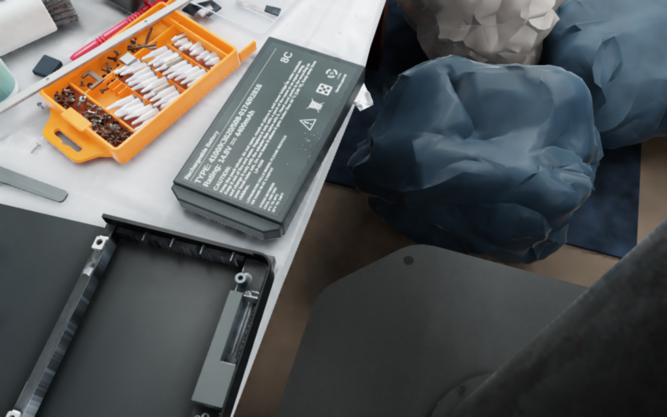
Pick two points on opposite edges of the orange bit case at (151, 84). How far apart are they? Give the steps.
Physical size ≈ 14.3 cm
Edges: (52, 144), (226, 41)
Size in pixels = √((226 - 52)² + (144 - 41)²) = 202 px
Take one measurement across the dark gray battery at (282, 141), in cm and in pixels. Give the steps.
Physical size ≈ 8.0 cm
Edges: (220, 109), (322, 162)
Size in pixels = √((322 - 220)² + (162 - 109)²) = 115 px
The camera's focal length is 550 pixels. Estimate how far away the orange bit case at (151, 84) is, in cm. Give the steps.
Distance from the camera = focal length · physical size / size in pixels = 550 · 14.3 / 202 = 38.9 cm
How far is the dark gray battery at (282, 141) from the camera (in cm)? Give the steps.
Distance from the camera = focal length · physical size / size in pixels = 550 · 8.0 / 115 = 38.3 cm
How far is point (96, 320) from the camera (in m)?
0.320
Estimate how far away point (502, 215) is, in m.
0.927
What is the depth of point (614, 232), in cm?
116.7
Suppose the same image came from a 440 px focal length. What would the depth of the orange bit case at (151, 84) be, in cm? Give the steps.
Distance from the camera = focal length · physical size / size in pixels = 440 · 14.3 / 202 = 31.1 cm
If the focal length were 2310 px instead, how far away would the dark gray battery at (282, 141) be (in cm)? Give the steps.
Distance from the camera = focal length · physical size / size in pixels = 2310 · 8.0 / 115 = 160.7 cm
